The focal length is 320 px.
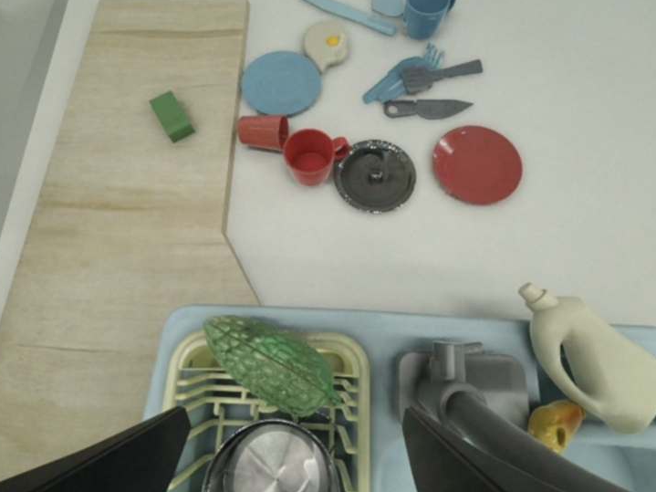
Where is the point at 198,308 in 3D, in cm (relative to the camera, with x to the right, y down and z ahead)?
(-10.1, 4.8, 24.6)

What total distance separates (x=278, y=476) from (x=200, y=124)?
0.38 meters

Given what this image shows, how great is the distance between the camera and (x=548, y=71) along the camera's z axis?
0.43 m

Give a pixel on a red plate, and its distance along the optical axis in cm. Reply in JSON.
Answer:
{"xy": [488, 154], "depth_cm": 39.0}

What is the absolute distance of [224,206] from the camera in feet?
1.20

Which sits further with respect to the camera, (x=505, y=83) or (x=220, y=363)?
(x=505, y=83)

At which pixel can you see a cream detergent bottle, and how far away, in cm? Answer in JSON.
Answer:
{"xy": [602, 375], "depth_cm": 20.4}

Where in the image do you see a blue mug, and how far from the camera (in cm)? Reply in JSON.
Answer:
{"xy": [424, 0], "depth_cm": 43.9}

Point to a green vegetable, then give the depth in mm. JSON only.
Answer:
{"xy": [278, 383], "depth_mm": 184}

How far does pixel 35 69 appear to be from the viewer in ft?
4.47

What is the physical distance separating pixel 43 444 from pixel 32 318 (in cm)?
12.3

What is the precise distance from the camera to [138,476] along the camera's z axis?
8.0 cm

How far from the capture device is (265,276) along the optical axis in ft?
1.15

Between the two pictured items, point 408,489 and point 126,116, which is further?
point 126,116

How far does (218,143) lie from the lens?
385 mm

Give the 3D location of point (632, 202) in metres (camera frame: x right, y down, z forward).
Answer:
(0.353, -0.051, 0.375)

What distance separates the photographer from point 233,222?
1.209 ft

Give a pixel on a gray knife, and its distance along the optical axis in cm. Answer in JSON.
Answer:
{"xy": [452, 108], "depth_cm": 41.0}

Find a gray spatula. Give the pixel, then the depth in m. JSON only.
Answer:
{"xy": [418, 82], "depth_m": 0.418}

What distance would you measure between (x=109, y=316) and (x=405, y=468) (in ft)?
1.04

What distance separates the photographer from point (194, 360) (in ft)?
0.79

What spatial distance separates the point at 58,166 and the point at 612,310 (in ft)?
2.12

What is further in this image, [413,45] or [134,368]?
[413,45]
